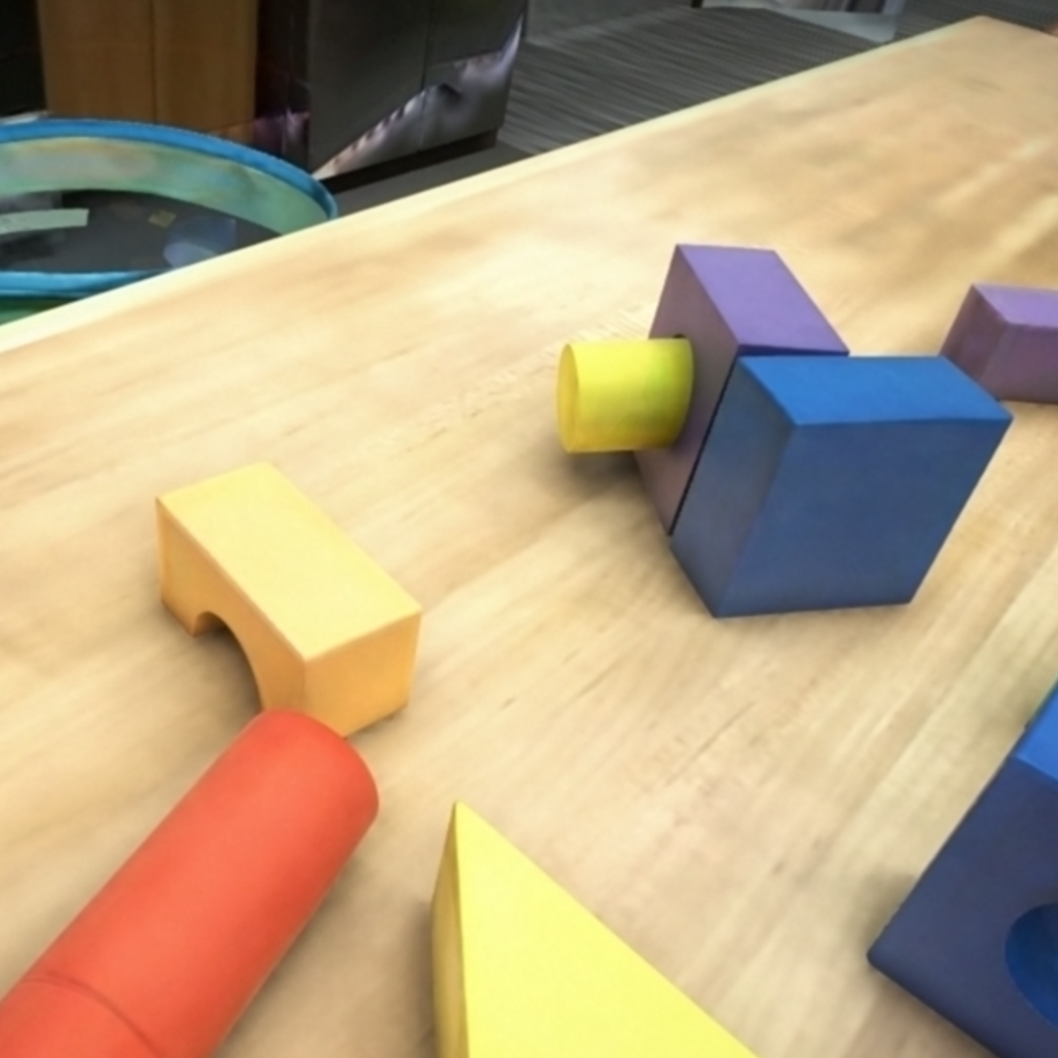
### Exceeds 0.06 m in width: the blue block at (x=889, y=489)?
Yes.

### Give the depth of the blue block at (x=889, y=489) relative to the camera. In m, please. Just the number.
0.335

